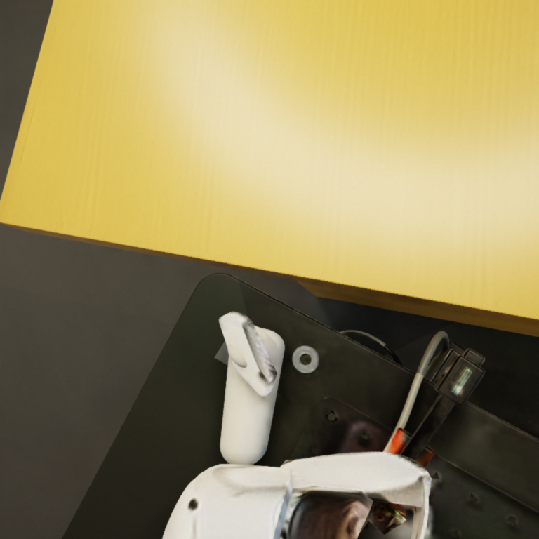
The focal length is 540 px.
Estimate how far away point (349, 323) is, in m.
1.363
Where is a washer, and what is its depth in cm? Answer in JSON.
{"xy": [309, 368], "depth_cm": 38.6}
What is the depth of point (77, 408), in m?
1.483
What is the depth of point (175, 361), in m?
0.411
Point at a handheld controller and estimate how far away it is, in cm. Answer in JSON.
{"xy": [248, 421], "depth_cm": 36.1}
